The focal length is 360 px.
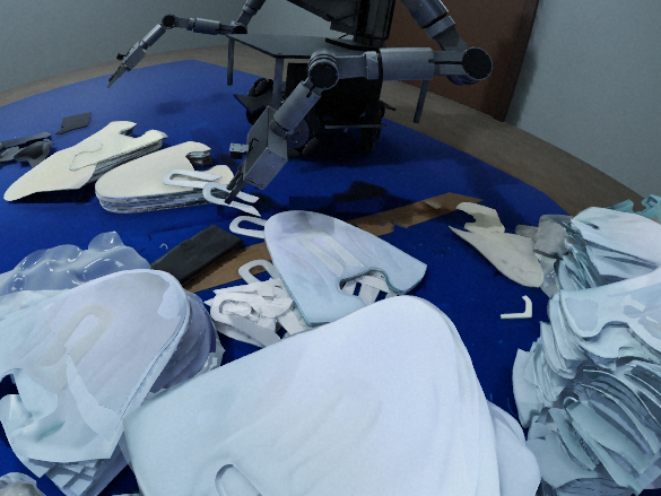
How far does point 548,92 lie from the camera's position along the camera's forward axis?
1702 mm

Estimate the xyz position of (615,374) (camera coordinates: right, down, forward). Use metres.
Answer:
(0.371, 0.161, 0.344)

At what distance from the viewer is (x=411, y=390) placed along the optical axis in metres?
0.312

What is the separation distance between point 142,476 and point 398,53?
673 millimetres

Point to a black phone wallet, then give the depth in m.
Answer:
(182, 258), 0.606 m

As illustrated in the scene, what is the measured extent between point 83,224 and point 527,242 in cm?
107.2

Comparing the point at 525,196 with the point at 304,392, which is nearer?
the point at 304,392

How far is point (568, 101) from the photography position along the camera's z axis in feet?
5.384

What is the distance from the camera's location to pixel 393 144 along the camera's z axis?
1.243 m

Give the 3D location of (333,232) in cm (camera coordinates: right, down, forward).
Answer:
(0.7, -3.2, 73.1)

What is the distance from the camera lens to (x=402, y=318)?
362 millimetres

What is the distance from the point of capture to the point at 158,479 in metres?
0.258

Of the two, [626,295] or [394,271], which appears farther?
[394,271]

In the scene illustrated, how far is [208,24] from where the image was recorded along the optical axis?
3.584 ft

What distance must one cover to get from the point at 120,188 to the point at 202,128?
0.516 meters

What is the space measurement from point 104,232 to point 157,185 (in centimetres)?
16.1

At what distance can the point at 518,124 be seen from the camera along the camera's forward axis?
192.0 centimetres

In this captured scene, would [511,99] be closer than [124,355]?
No
